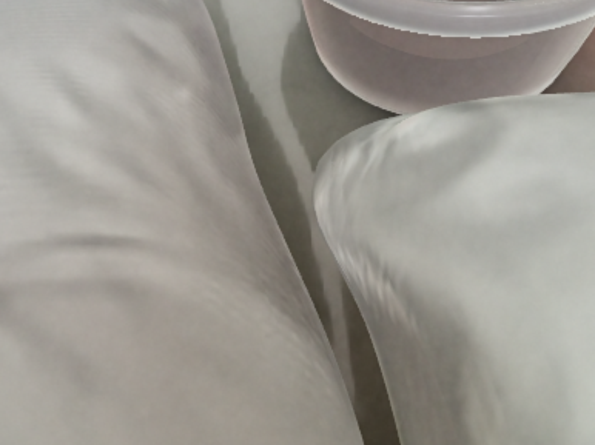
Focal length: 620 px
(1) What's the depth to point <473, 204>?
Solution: 7.3 cm
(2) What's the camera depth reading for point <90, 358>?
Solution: 6.4 cm
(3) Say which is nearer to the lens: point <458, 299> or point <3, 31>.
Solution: point <458, 299>
